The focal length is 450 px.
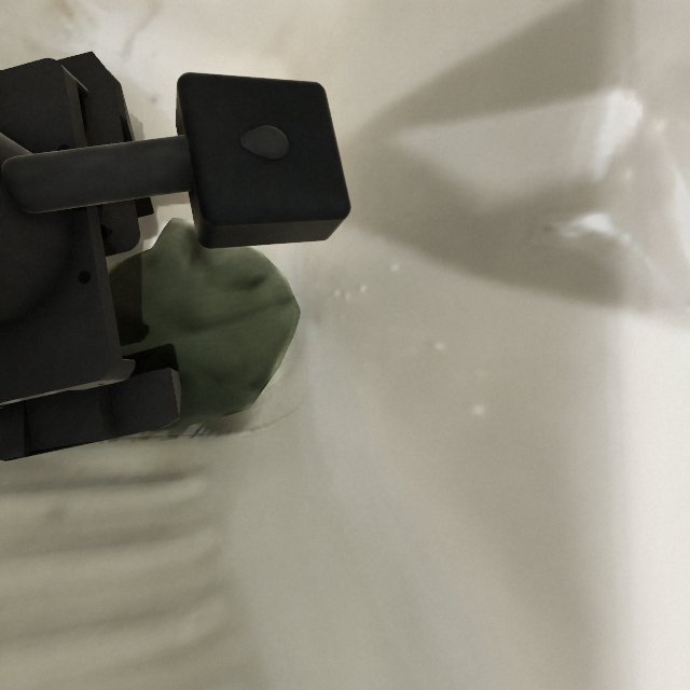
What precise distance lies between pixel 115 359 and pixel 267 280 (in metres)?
0.131

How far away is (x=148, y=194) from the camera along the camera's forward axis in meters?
0.118

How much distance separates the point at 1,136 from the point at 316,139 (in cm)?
8.3

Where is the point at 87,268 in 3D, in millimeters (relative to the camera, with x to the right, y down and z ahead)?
(-76, -22, 132)

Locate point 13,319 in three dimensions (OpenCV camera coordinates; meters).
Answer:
(-0.098, -0.007, 0.132)

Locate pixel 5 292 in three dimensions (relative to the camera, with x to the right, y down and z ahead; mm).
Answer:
(-91, -14, 119)

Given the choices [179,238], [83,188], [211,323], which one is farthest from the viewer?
[179,238]

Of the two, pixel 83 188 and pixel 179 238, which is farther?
pixel 179 238

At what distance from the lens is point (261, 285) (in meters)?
0.248

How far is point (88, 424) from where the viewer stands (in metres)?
0.151

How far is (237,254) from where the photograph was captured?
0.813ft

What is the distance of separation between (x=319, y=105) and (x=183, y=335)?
11.5cm

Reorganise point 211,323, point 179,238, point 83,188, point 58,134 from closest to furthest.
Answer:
point 83,188 → point 58,134 → point 211,323 → point 179,238

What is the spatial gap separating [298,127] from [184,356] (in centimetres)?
11.5

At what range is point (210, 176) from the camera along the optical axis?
11.1cm

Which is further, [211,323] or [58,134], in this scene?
[211,323]

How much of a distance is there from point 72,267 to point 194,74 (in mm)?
65

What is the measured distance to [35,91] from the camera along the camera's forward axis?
0.451ft

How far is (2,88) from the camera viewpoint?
13.9cm

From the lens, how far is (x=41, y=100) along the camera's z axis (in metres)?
0.137

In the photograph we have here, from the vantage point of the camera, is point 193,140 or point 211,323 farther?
point 211,323

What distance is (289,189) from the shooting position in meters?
0.119

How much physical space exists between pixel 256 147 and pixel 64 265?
67 mm
